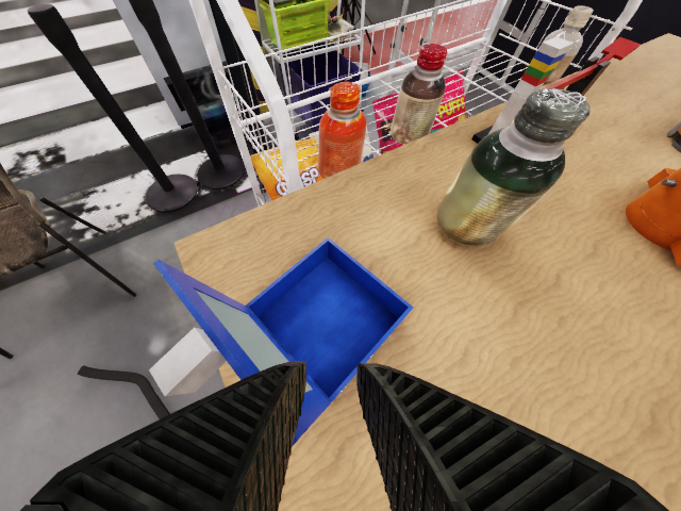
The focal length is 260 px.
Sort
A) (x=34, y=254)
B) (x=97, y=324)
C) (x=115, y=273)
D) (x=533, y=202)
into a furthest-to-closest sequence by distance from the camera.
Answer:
1. (x=115, y=273)
2. (x=97, y=324)
3. (x=34, y=254)
4. (x=533, y=202)

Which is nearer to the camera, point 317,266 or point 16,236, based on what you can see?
point 317,266

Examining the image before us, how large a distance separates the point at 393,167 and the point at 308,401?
0.954 feet

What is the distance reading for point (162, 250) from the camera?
1299mm

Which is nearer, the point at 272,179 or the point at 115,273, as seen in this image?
the point at 272,179

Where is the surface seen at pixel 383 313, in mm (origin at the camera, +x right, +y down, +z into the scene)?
(36, 51, 236)

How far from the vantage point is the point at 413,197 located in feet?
1.03

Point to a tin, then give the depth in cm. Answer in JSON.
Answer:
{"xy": [326, 299], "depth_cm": 23.9}

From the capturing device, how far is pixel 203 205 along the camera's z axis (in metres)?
1.46

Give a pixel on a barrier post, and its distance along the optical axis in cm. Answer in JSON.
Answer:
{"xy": [221, 166], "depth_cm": 155.5}

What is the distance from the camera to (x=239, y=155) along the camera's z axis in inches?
66.65

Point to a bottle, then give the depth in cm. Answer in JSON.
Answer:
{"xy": [520, 175], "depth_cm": 20.3}

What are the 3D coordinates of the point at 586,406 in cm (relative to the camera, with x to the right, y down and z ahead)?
(18.4, 11.4, 21.3)

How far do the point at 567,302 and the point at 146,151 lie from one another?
162.7 centimetres

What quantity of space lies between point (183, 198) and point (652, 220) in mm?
1718

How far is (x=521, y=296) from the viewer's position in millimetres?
257

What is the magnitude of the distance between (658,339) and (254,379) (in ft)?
1.13

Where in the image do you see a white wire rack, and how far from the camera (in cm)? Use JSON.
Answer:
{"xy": [201, 16], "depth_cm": 34.2}

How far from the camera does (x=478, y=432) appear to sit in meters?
0.05

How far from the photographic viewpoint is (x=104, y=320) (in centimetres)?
110.2

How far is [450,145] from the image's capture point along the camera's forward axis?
367mm
